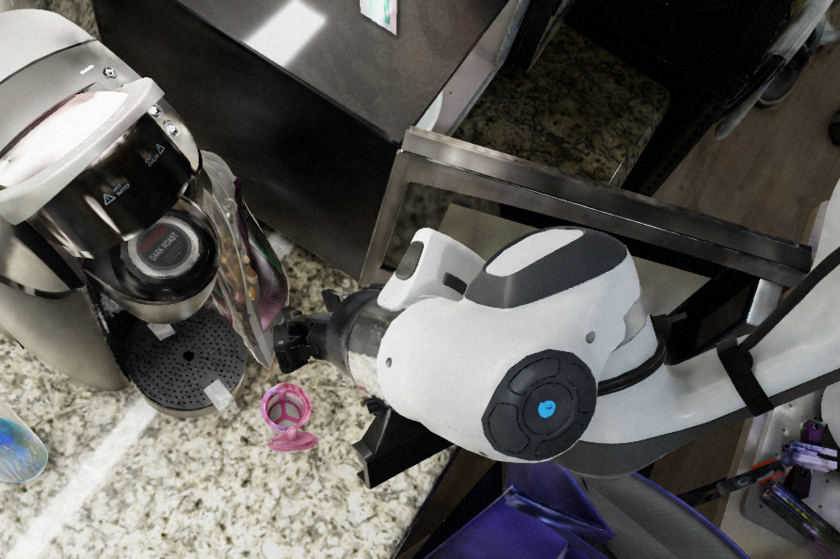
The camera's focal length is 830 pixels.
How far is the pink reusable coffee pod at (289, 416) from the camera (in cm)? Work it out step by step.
Real size ≈ 4.5 cm
Edges: (265, 421), (310, 413)
Apparent size = sqrt((310 - 265)^2 + (421 - 413)^2) = 46 px
Distance from the camera = focal length * real size / apparent size = 830 * 4.5 / 46 = 81.2 cm
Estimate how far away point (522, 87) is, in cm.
110.1
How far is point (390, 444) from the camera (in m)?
0.626
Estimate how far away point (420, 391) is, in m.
0.510
